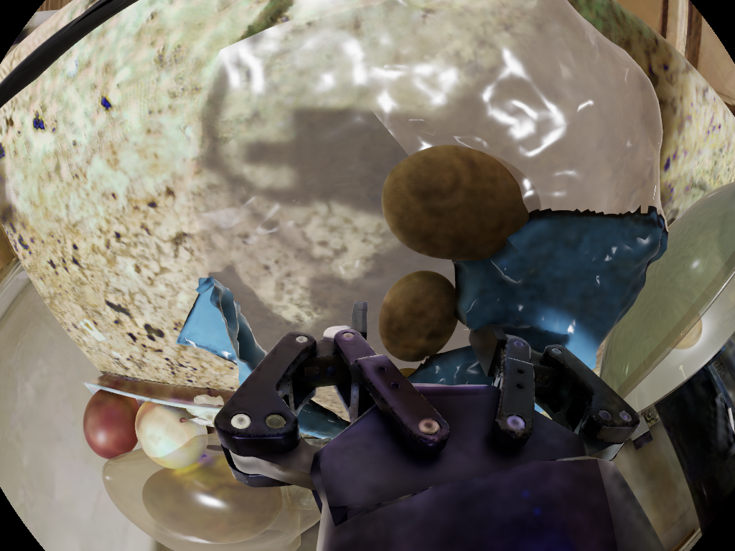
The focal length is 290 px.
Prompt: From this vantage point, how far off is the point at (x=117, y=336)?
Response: 220 millimeters

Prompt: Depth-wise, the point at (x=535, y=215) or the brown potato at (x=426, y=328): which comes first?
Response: the point at (x=535, y=215)

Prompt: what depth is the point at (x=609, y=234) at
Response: 106 millimeters

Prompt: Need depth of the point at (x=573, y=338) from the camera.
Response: 124 millimeters

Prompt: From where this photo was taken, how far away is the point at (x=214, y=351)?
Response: 204 millimeters

